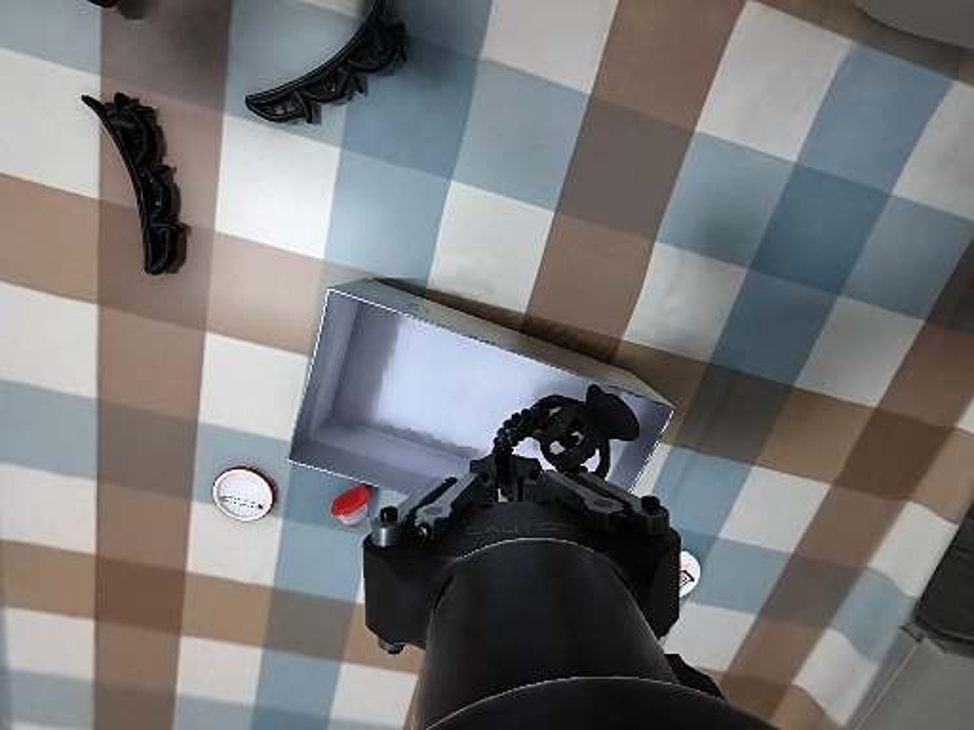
Comparing the long black hair clip at x=130, y=128 and the red rimmed pin badge at x=236, y=499, the smaller distance from the camera belongs to the long black hair clip.
The estimated width of the red rimmed pin badge at x=236, y=499 is 4.4 cm.
